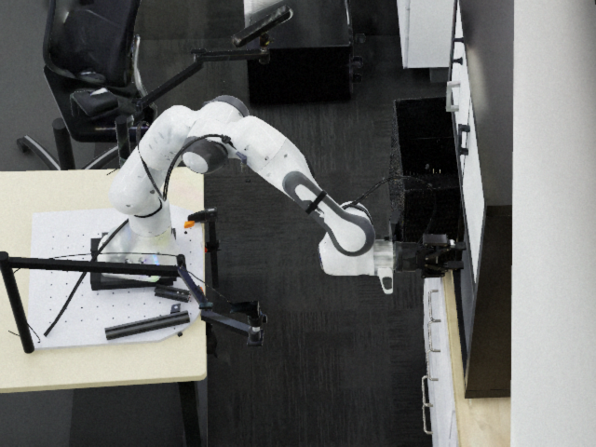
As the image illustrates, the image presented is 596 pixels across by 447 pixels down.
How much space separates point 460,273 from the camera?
4.285m

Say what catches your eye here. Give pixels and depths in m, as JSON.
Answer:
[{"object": "slotted rail", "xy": [146, 326], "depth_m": 4.309}]

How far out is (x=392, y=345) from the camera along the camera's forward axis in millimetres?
5240

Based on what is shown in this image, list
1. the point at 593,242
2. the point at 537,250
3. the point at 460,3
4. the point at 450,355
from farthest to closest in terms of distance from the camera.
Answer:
the point at 450,355 > the point at 460,3 > the point at 537,250 > the point at 593,242

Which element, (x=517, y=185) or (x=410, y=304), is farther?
(x=410, y=304)

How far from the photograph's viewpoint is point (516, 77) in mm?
2989

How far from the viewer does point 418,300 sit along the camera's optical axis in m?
5.355

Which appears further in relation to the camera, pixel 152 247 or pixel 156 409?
pixel 156 409

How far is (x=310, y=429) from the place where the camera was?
504.4 centimetres

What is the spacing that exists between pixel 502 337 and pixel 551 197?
1.320m

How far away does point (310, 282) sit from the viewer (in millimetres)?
5404

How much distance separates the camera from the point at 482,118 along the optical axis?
3.647 meters

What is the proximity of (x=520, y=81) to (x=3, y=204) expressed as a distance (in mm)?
2106

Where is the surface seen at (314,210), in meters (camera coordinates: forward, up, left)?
(3.813, 0.029, -0.038)

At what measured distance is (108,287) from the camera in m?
4.409

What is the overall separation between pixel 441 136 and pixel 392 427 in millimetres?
1097

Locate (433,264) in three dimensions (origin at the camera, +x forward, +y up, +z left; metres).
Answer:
(3.962, -0.101, -0.329)

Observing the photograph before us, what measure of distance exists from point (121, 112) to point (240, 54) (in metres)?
0.807
